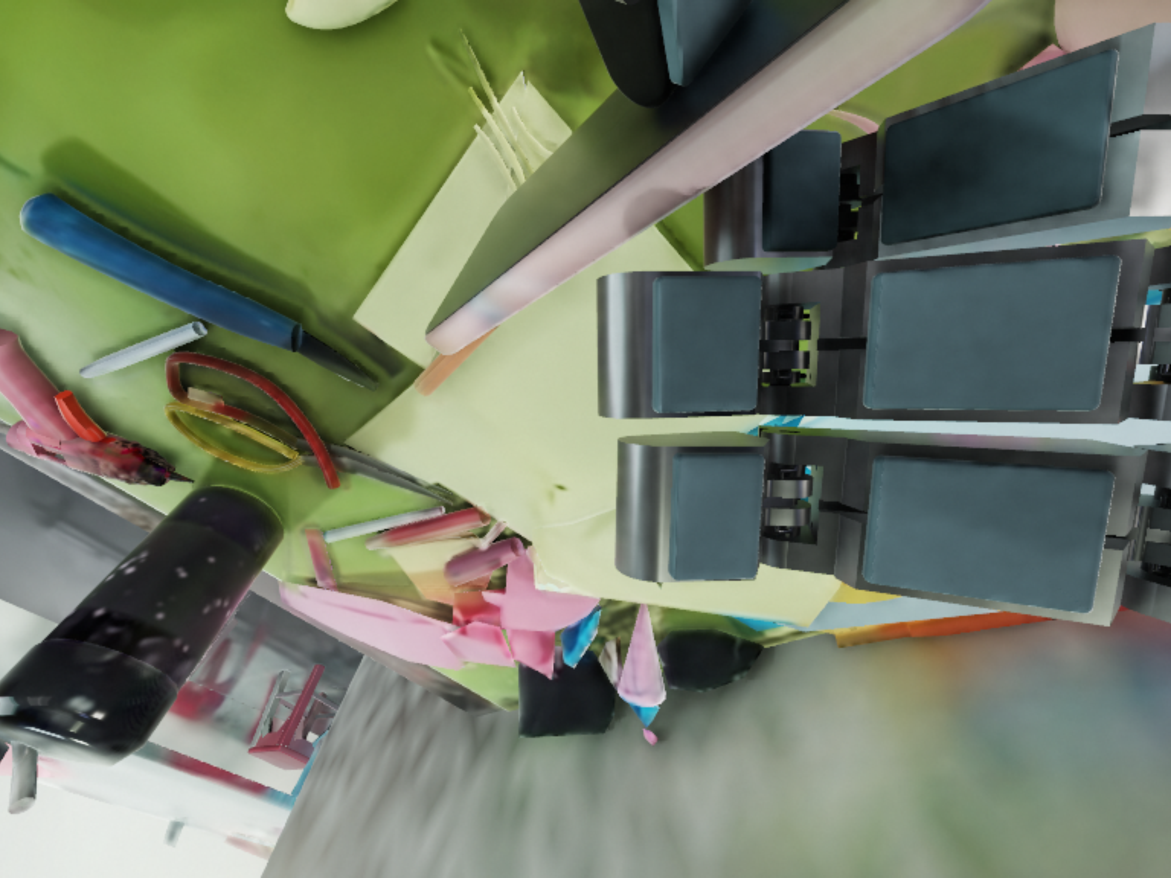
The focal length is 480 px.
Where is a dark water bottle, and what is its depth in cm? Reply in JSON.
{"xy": [144, 624], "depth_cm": 30.2}
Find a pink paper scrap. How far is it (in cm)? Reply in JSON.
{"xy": [343, 613], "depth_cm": 48.1}
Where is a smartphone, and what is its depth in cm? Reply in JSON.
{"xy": [651, 162], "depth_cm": 8.1}
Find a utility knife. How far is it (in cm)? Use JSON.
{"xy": [58, 235], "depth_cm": 25.4}
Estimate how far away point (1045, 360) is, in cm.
7.2
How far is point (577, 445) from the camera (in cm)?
31.5
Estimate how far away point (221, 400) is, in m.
0.323
